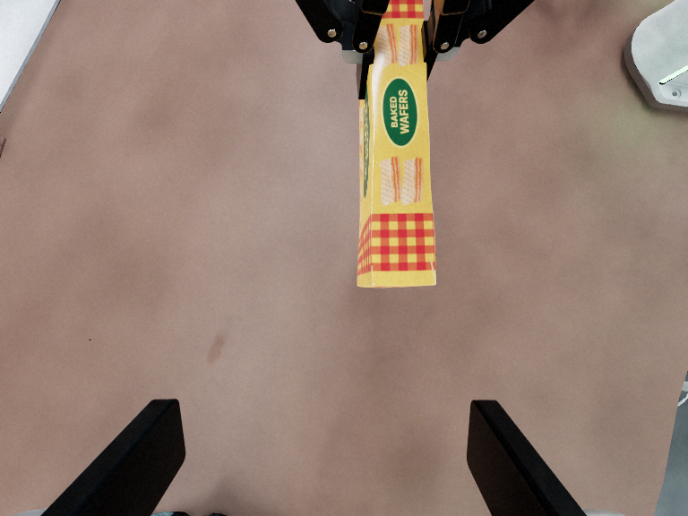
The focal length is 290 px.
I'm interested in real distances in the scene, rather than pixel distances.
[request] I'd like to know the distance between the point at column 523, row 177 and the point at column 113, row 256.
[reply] 0.670 m
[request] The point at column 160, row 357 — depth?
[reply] 0.443 m
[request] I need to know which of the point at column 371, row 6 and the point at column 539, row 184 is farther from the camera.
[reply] the point at column 539, row 184
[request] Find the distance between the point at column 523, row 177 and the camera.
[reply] 0.475 m
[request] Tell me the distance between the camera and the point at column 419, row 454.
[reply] 0.433 m
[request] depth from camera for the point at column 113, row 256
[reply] 0.457 m
